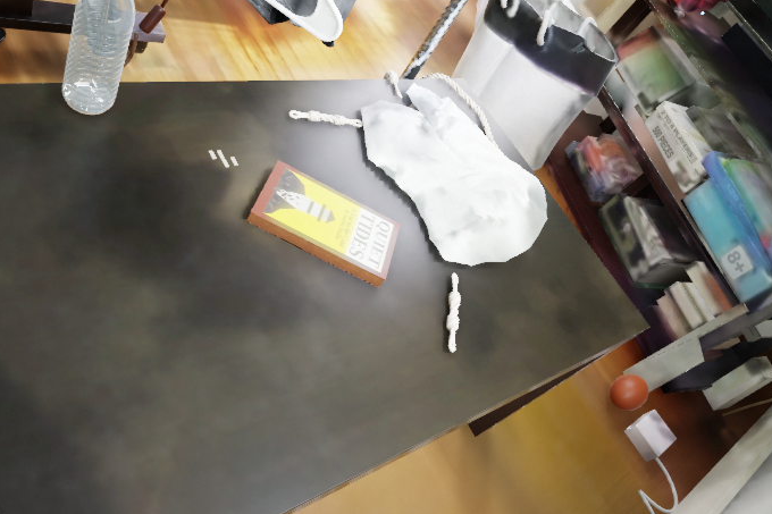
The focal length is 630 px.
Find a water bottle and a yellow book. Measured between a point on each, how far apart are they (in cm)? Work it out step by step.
Water bottle: pixel (90, 62), depth ≈ 70.4 cm
Yellow book: pixel (351, 230), depth ≈ 82.4 cm
Difference across the image ≈ 34.6 cm
Depth difference = 82.4 − 70.4 = 12.0 cm
Total distance = √(difference across the image² + depth difference²) = √(34.6² + 12.0²) = 36.6 cm
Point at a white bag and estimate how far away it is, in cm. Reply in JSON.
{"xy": [437, 170], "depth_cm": 95.0}
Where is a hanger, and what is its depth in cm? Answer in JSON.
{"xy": [332, 24], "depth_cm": 72.7}
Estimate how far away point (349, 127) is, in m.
0.986
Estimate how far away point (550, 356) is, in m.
0.878
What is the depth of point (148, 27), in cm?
139.2
